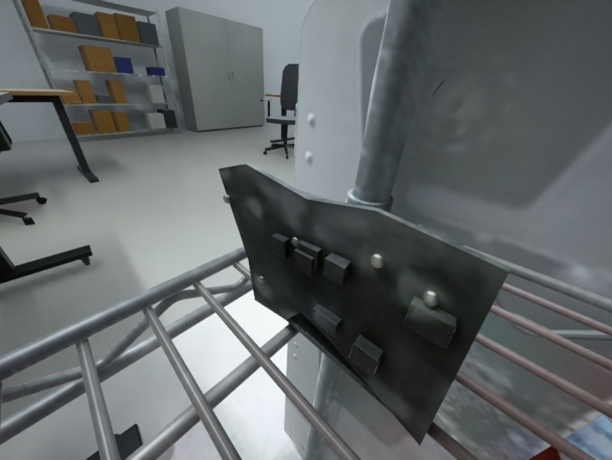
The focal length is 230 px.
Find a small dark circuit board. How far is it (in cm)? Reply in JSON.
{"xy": [402, 348], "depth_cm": 5.1}
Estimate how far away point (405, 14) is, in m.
0.110
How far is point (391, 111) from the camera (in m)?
0.130
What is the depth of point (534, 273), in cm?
10.6
